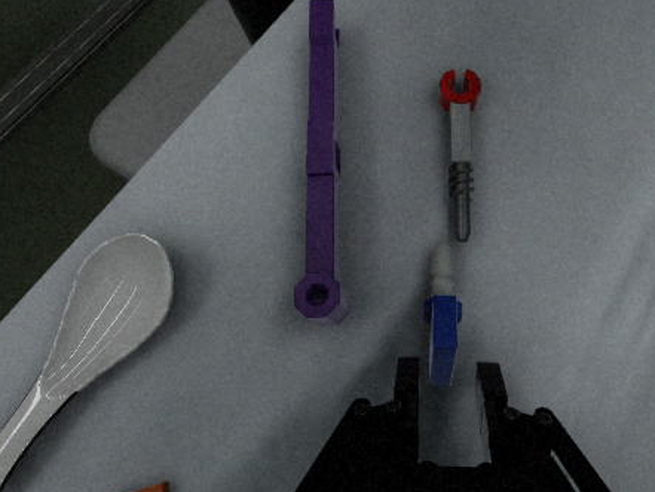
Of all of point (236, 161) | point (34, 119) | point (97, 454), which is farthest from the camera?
point (34, 119)

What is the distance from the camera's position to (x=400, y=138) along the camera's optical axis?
0.231m

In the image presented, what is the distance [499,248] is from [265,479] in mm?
140

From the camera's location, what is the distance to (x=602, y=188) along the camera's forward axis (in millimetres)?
204

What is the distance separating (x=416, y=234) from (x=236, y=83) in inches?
5.08

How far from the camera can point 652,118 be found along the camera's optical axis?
0.207 metres

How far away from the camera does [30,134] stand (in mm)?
1027

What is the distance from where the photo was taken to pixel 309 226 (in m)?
0.201

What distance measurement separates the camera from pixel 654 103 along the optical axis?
209 millimetres

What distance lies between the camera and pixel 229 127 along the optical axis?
25.0cm

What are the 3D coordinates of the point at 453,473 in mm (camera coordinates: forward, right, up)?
(120, 34, -59)

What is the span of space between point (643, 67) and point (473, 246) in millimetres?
141

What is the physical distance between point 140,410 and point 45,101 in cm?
101.8

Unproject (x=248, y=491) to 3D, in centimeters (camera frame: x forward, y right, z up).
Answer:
(20.2, -2.9, -9.8)

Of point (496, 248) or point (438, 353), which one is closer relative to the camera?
point (438, 353)

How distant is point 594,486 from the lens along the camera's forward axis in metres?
0.115

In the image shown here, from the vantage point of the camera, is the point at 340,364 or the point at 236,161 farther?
the point at 236,161
